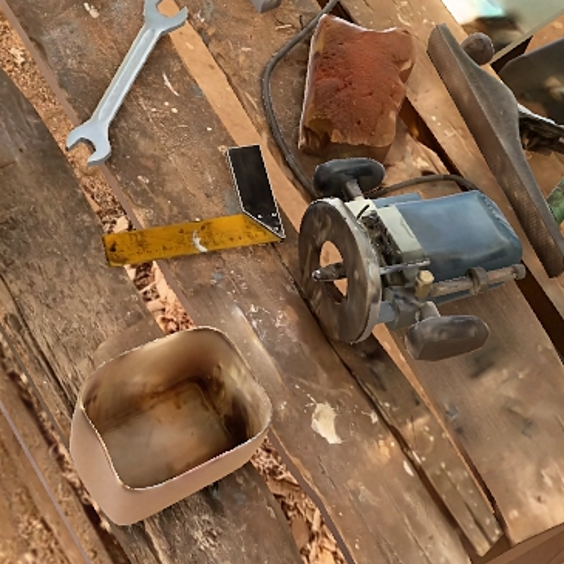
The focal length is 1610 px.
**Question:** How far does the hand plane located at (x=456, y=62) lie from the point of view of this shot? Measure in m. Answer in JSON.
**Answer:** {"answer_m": 1.87}

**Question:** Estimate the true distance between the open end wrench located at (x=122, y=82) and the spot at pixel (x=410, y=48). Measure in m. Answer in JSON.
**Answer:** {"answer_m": 0.34}

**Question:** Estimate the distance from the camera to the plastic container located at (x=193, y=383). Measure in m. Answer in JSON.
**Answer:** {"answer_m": 1.69}

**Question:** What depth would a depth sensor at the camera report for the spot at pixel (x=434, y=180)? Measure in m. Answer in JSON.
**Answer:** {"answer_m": 1.85}

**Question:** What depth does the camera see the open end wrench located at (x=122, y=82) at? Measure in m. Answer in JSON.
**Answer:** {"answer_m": 1.83}

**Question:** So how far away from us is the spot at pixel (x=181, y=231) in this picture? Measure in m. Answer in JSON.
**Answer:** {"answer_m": 1.77}

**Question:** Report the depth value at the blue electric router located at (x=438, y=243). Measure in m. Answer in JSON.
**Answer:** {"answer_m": 1.69}

